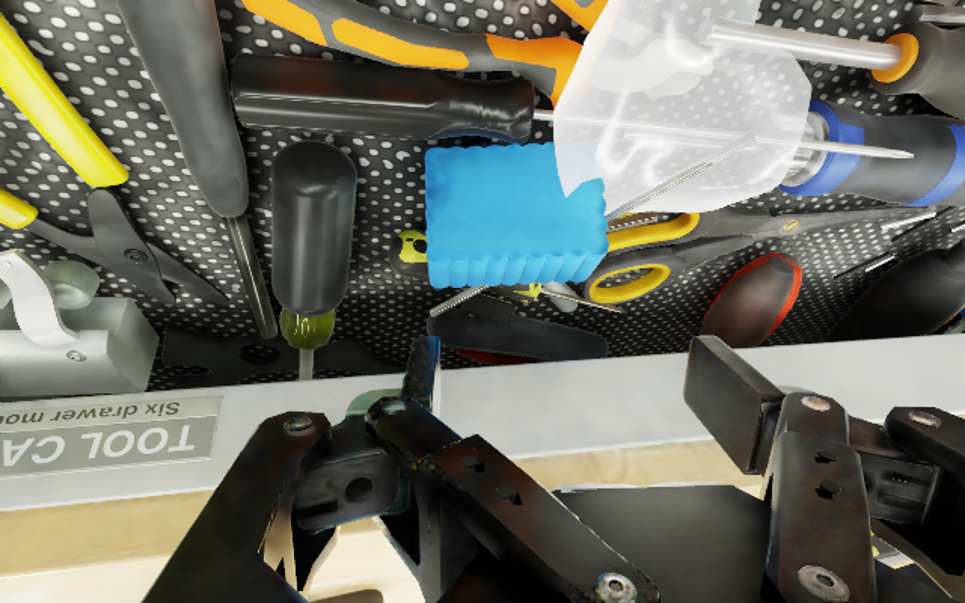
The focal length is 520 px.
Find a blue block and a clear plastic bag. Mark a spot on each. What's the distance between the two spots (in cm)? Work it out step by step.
Blue block: at (525, 213), depth: about 18.1 cm
Clear plastic bag: at (662, 113), depth: about 17.4 cm
Offset across the image: about 5.5 cm
Depth offset = 18.1 - 17.4 = 0.7 cm
Distance = sqrt(offset across the image^2 + depth offset^2) = sqrt(5.5^2 + 0.7^2) = 5.5 cm
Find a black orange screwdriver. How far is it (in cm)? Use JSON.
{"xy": [925, 47], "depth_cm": 17.1}
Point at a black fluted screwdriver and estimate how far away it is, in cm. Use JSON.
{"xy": [377, 92], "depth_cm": 15.8}
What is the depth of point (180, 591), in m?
0.07
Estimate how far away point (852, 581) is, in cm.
6.4
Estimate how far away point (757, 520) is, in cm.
8.1
